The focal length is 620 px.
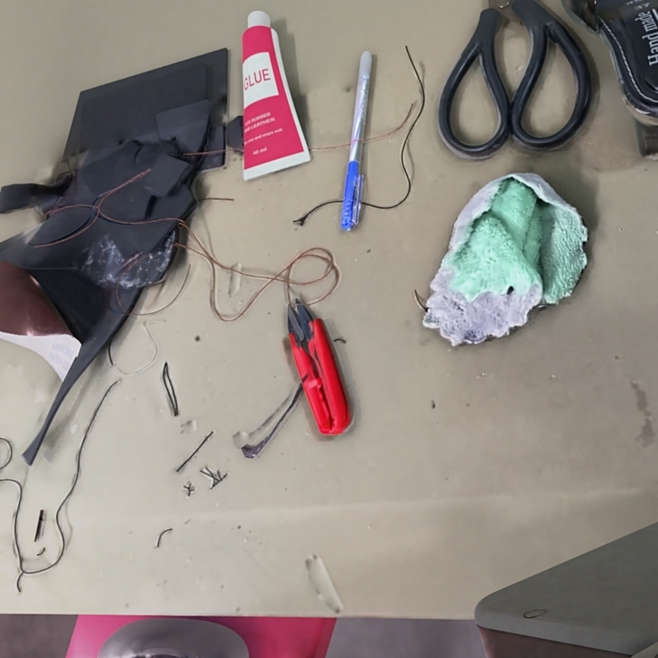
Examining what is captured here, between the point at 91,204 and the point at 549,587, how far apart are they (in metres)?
0.539

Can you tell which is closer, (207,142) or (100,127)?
(207,142)

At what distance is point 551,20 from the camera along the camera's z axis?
0.438m

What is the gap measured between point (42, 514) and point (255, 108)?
15.25 inches

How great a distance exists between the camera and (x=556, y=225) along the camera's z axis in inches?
15.63

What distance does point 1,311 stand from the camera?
588 millimetres

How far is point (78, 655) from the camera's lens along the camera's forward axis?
759 millimetres

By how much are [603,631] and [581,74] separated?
0.403m

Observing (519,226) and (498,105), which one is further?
(498,105)

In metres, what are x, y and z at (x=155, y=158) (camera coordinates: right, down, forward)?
(-0.157, -0.155, 0.558)

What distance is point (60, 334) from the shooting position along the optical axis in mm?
539

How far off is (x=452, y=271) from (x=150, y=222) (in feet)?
0.906

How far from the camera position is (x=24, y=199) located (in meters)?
0.618

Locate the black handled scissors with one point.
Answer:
(488,27)

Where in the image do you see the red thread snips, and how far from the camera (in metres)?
(329, 403), 0.436 metres

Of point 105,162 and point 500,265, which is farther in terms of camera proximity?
point 105,162

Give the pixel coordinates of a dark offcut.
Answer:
[180,139]

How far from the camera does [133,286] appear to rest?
53.4 centimetres

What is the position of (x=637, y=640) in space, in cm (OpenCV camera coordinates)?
(5.2, 5.3, 10.4)

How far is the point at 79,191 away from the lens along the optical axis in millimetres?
587
